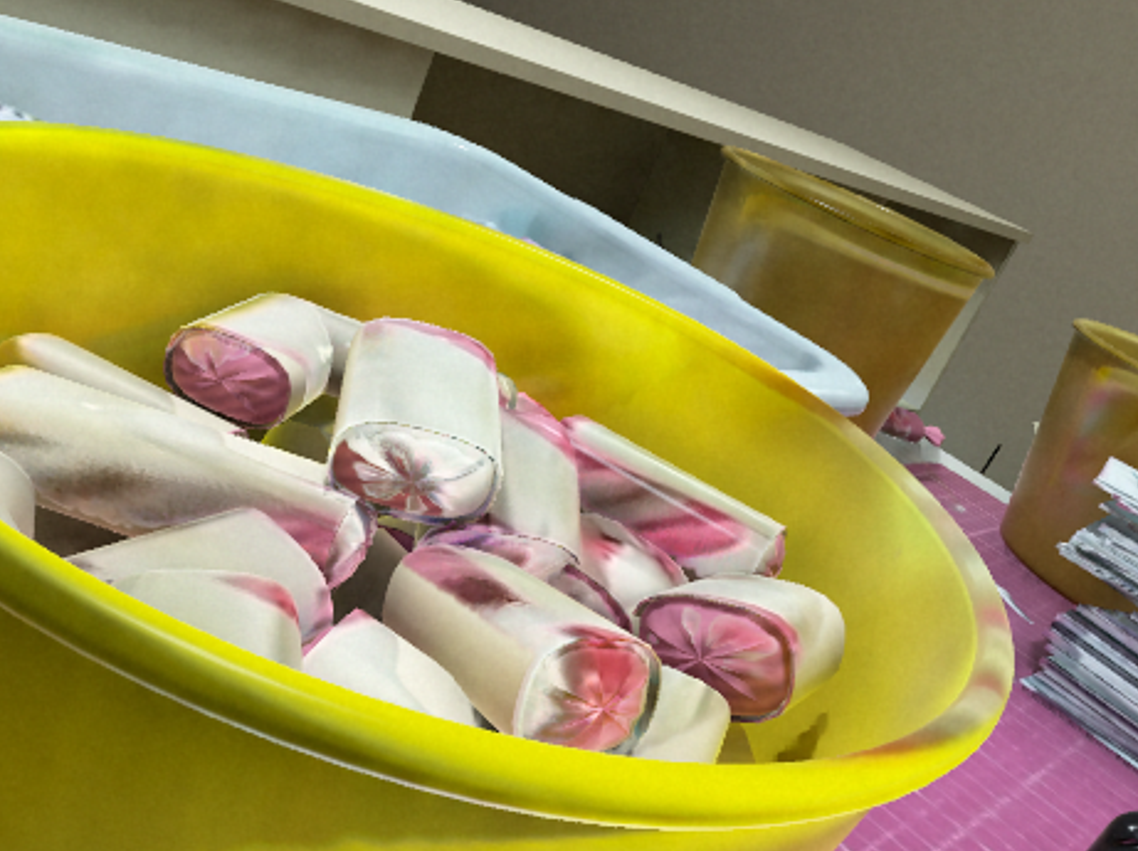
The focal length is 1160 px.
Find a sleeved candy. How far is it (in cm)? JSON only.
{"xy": [245, 373], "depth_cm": 18.5}
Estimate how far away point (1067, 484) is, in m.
0.537
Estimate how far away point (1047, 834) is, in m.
0.340
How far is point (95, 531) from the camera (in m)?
0.166
